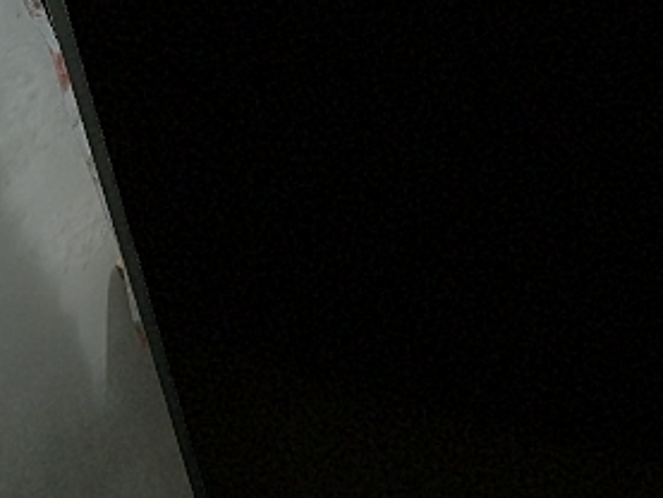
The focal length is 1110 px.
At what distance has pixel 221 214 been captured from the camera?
56.72 inches

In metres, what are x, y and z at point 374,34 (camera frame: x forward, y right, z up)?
(1.184, 0.045, 0.225)

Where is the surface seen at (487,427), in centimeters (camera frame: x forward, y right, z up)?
(145.8, 20.2, -23.3)

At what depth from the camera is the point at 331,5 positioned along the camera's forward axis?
1186 mm

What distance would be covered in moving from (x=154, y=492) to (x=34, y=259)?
1.796 feet

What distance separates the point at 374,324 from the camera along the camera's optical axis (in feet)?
4.70

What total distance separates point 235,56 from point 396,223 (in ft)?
0.88

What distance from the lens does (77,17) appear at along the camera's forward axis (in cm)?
132.9

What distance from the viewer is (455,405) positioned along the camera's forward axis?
1459mm

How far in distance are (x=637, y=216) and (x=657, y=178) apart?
5.1 centimetres

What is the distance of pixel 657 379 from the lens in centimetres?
128.3

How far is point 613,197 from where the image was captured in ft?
3.78

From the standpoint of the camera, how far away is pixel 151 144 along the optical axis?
1432 millimetres

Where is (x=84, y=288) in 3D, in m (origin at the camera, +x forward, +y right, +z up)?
(1.694, -0.380, -0.061)

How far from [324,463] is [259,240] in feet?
1.38

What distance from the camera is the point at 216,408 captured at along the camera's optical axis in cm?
172.0
